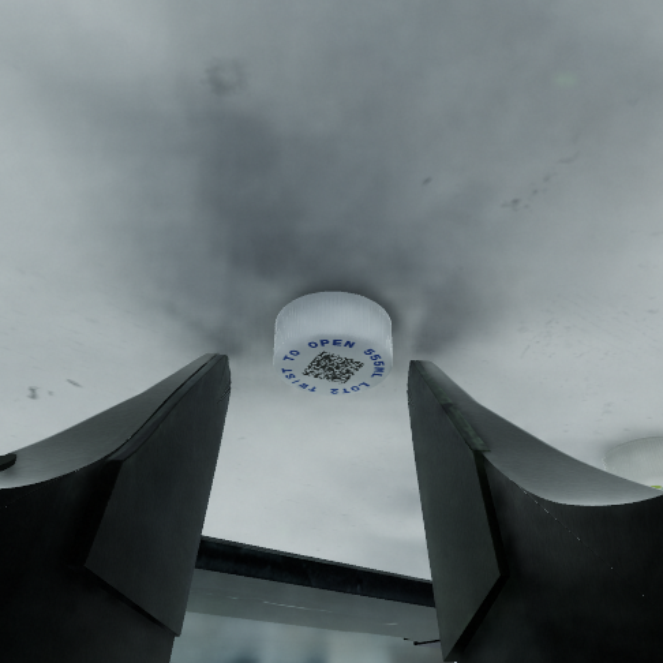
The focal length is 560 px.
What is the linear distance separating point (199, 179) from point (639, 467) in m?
0.175

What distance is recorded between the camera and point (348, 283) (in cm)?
13.1

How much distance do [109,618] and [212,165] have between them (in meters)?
0.077

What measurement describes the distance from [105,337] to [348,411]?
0.257 feet

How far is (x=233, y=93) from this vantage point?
0.092 meters

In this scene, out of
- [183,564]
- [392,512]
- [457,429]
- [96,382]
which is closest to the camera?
[457,429]

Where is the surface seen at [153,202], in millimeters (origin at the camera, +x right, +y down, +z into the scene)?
(-36, -26, 112)

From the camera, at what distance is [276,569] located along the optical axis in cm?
35.7

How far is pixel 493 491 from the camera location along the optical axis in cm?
8.0

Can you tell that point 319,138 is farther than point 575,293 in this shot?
No

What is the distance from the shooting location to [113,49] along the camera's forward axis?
86mm

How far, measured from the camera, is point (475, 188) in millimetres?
108

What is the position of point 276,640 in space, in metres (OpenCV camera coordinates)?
(-0.056, 0.310, 0.578)

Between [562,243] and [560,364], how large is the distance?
0.051 meters

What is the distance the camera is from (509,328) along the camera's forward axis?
146 millimetres

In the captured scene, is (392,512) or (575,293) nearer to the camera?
(575,293)

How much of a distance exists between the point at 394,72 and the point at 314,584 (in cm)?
34.7

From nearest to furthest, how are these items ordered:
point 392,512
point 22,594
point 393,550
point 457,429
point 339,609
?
point 22,594
point 457,429
point 392,512
point 393,550
point 339,609

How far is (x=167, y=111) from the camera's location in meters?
0.095

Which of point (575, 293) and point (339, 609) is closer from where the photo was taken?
point (575, 293)

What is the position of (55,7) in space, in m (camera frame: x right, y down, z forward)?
(-0.041, -0.048, 0.081)

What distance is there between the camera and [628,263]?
125mm

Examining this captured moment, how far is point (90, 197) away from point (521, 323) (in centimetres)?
10.6
